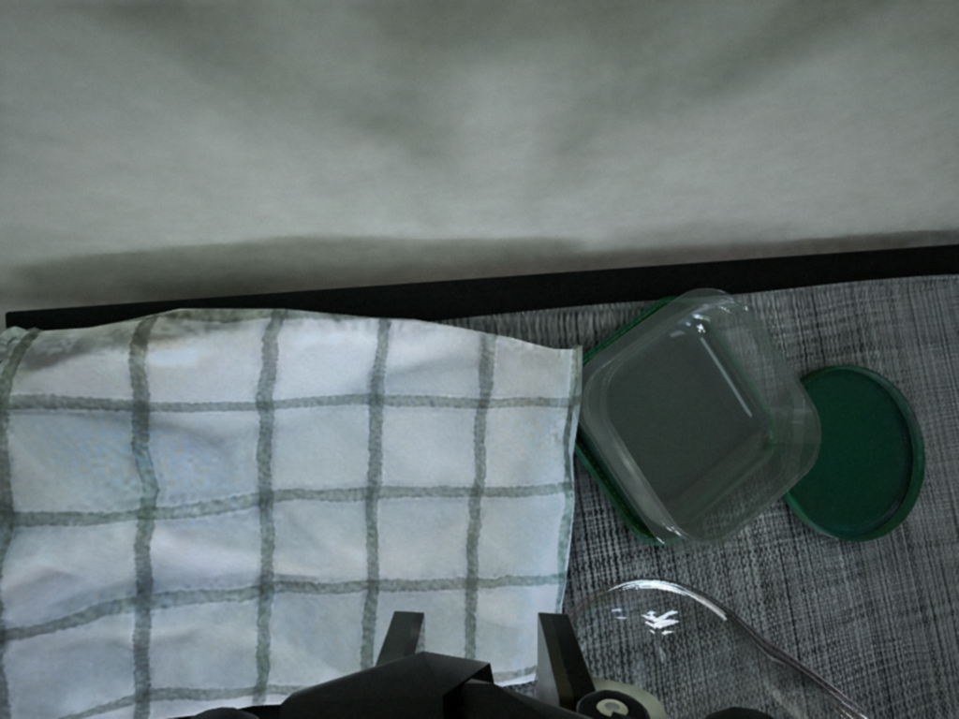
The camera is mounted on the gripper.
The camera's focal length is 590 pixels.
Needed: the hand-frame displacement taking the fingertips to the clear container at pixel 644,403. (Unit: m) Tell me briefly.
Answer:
Looks like 0.073 m to the right, 0.051 m up and 0.121 m forward.
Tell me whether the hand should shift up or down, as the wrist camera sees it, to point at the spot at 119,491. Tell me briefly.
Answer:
Up, in the camera frame.
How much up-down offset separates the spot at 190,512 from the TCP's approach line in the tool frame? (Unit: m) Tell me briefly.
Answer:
Shift 0.020 m up to line up.
